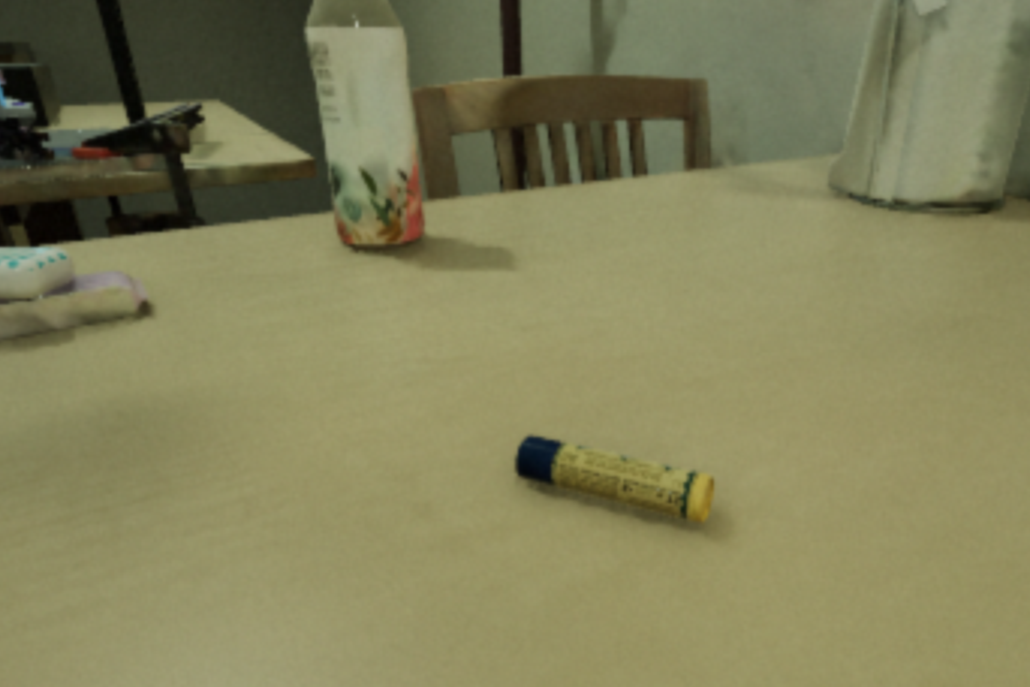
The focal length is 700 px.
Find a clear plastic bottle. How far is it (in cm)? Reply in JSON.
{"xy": [356, 79], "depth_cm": 47.7}
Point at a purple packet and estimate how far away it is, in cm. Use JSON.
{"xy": [124, 293], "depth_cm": 39.3}
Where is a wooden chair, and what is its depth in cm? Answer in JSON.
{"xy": [555, 103], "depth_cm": 98.8}
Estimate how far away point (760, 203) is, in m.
0.696
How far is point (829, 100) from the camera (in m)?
1.041
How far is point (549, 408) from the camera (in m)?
0.303
